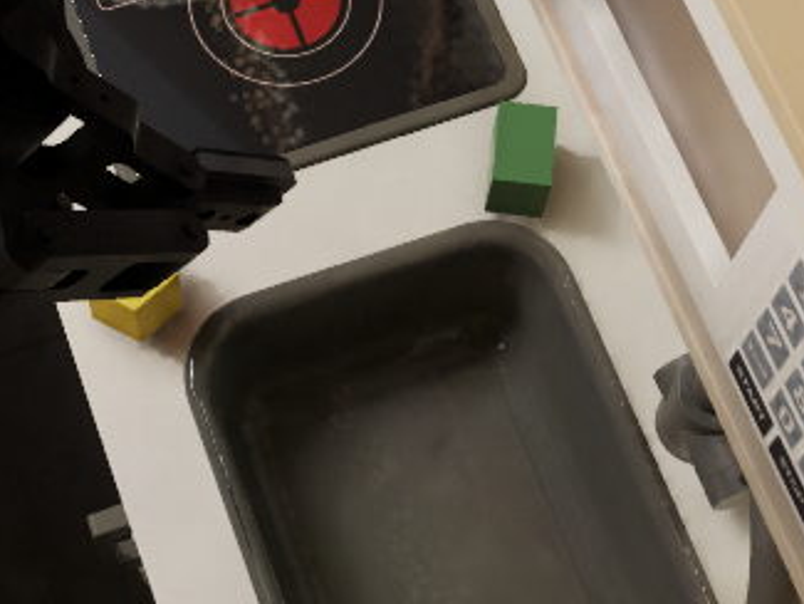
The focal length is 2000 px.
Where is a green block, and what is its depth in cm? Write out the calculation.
Position in the image: (510, 184)
Opposite edges: (515, 214), (526, 104)
Apparent size = sqrt((526 - 515)^2 + (214 - 104)^2) = 111 px
True size: about 5.1 cm
Depth = focal length * true size / apparent size = 2000 * 5.1 / 111 = 91.9 cm
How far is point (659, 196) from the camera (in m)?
0.61
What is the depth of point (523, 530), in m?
0.91
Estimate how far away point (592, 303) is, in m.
0.89
